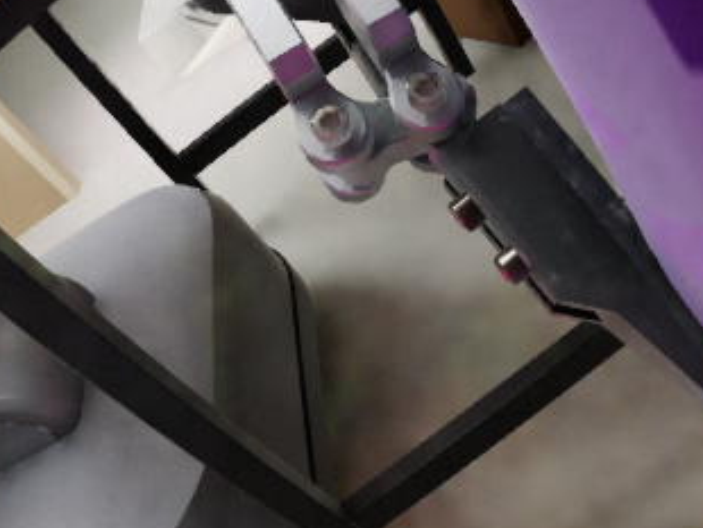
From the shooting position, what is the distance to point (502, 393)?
0.674 meters

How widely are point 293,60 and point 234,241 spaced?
2.774ft

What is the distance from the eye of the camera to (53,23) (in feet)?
3.367

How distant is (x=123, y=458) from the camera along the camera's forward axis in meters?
0.739

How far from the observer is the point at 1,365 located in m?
0.792

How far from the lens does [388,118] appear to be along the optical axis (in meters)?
0.116

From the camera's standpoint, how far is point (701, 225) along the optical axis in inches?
3.28

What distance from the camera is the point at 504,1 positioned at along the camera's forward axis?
1.229 meters

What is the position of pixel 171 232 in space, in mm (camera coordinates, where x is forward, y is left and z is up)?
(934, 205, 37)

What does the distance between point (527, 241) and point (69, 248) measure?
39.92 inches

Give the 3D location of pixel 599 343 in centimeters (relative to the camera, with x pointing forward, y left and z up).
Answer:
(67.0, -20.6, -6.5)

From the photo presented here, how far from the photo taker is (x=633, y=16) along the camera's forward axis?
0.067m

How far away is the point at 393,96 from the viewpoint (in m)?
0.110

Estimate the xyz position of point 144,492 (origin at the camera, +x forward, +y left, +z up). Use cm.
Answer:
(70.4, 18.6, -19.9)
